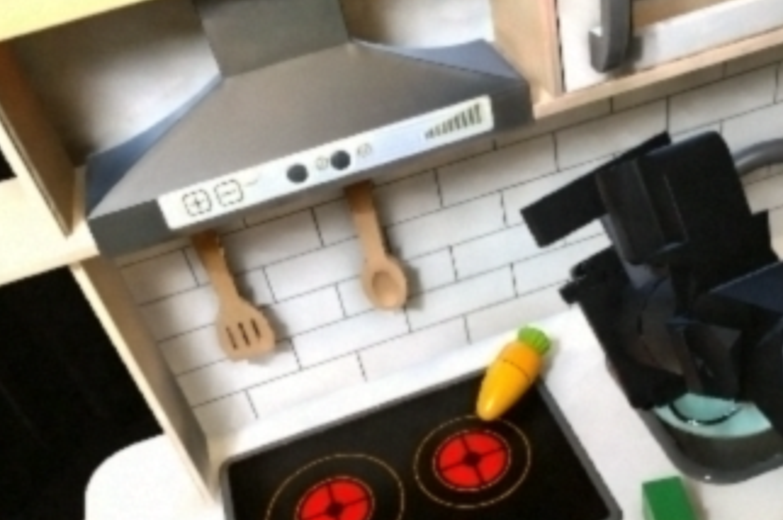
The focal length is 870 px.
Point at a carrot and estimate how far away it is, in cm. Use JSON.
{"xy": [494, 404], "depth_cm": 68.8}
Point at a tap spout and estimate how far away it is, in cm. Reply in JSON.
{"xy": [762, 156], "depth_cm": 68.8}
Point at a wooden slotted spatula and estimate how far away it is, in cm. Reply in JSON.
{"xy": [222, 285], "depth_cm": 64.2}
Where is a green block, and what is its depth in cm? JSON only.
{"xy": [662, 506], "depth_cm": 57.7}
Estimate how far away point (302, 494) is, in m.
0.68
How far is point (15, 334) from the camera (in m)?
1.46
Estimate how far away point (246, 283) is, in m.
0.67
